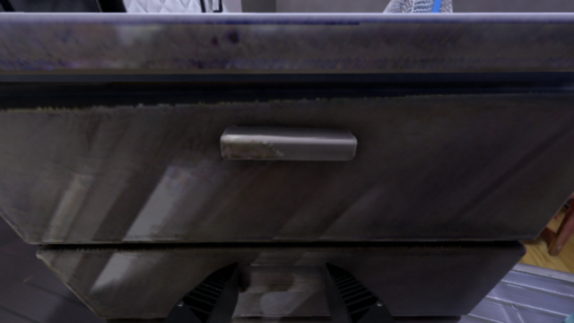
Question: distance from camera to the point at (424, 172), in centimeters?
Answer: ~12.3 centimeters

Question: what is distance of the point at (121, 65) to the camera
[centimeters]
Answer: ~8.4 centimeters

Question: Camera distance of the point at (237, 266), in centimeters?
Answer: ~15.8 centimeters

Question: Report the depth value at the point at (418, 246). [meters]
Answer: ~0.159 meters

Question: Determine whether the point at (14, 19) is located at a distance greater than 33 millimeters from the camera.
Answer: Yes

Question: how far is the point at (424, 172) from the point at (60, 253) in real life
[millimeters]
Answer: ~249 millimeters

